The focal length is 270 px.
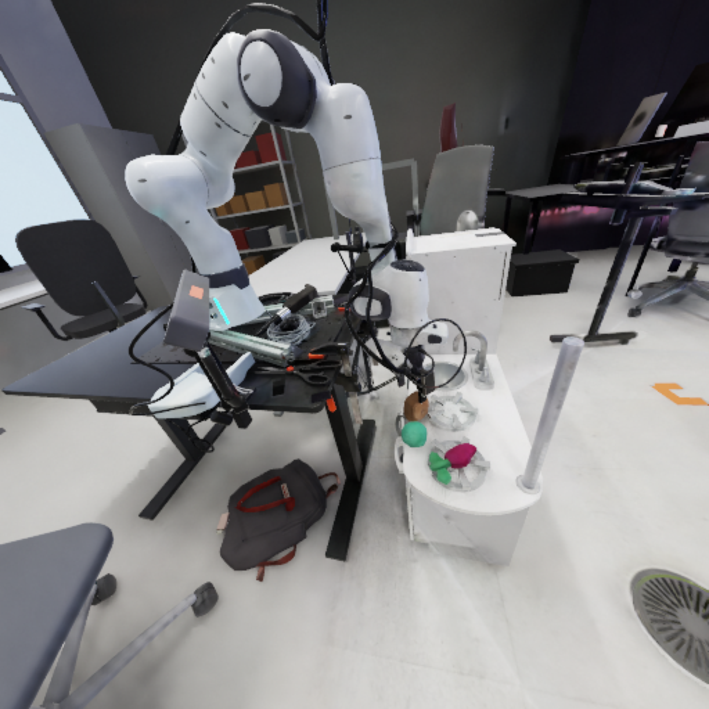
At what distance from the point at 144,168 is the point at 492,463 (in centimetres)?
95.1

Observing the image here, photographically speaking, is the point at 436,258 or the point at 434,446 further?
the point at 436,258

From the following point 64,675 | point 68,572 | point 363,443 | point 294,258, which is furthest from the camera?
point 294,258

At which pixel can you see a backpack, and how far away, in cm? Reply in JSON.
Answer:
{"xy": [279, 501], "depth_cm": 100.6}

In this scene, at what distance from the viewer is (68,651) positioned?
720mm

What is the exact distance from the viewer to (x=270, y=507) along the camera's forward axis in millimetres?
999

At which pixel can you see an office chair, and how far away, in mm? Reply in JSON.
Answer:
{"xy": [29, 597], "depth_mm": 517}

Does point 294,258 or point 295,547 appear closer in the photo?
point 295,547

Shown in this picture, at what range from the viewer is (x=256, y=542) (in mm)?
941

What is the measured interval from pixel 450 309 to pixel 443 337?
1.265ft

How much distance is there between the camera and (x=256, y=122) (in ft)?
1.720

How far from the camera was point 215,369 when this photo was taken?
0.394m

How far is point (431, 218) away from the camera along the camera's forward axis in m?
1.975

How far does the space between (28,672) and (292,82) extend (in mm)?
1004

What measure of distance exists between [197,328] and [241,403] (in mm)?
276

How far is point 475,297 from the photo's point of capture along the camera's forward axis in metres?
0.895

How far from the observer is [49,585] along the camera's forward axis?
1.746ft

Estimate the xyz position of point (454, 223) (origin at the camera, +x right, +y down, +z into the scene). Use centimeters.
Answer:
(68.2, -88.9, 185.2)

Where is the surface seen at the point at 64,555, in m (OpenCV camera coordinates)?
(-0.613, 0.425, 0.576)
